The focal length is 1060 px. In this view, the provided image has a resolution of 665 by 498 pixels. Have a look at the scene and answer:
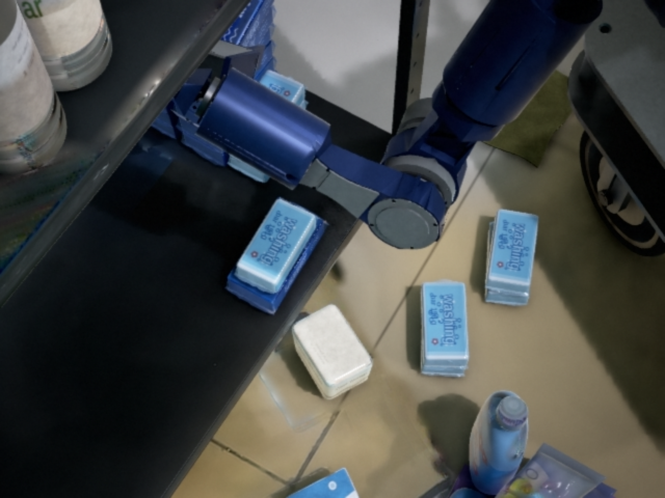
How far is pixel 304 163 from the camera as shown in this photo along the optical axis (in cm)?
81.2

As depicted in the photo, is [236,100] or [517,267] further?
[517,267]

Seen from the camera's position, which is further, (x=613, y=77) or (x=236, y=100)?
(x=613, y=77)

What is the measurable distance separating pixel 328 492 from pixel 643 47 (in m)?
0.560

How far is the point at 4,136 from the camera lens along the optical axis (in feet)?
1.888

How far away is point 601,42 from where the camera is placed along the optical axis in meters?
1.028

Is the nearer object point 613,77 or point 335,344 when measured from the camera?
point 613,77

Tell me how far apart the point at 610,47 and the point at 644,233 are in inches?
13.11

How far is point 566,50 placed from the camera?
2.367 feet

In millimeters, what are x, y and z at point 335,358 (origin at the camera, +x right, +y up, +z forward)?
(3, -120, 1162)

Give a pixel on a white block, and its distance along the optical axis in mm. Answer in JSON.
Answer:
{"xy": [330, 336], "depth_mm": 1173}

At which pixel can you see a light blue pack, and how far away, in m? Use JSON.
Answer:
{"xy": [283, 228], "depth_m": 1.189}

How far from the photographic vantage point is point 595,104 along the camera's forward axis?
109.5cm

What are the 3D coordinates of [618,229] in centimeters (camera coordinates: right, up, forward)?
(35.1, 2.4, 130.5)

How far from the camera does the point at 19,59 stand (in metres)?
0.540

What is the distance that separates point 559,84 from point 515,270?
1.031 ft

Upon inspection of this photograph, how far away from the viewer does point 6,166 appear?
0.603 meters

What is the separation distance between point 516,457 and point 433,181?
35.4 centimetres

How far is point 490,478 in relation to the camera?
1118 mm
